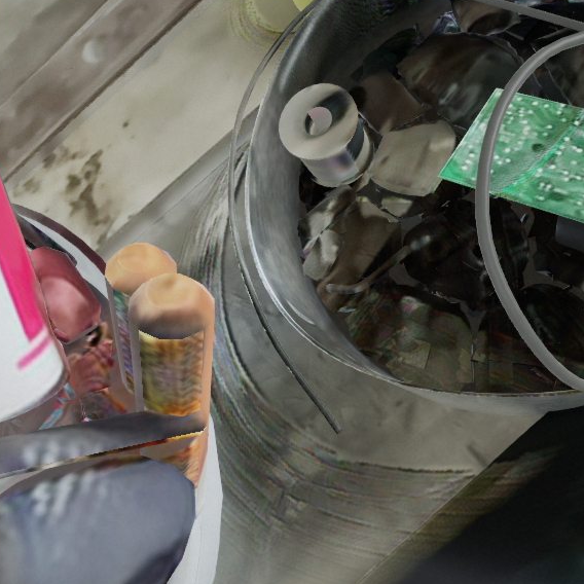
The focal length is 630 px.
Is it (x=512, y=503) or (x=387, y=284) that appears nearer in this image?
(x=512, y=503)

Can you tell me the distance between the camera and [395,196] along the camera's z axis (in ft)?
1.248

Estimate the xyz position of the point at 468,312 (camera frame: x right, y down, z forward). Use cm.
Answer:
(10.3, 1.2, 36.4)

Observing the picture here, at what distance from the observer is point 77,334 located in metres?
0.260

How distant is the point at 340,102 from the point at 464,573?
0.875ft

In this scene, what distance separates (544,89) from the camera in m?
0.349

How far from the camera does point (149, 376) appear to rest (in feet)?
0.538

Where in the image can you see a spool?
[318, 111]

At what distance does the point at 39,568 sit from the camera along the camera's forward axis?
0.166m

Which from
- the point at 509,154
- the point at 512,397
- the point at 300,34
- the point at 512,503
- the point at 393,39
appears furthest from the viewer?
the point at 393,39

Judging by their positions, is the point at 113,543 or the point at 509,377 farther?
the point at 509,377

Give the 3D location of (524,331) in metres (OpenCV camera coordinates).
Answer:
(0.071, 0.012, 0.191)

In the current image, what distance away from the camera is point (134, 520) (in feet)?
0.563

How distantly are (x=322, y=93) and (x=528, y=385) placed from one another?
202mm

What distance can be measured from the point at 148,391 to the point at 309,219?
23.0 cm

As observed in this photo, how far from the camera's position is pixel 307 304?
374 mm

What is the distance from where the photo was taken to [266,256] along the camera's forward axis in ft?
1.152

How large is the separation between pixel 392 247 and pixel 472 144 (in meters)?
0.096
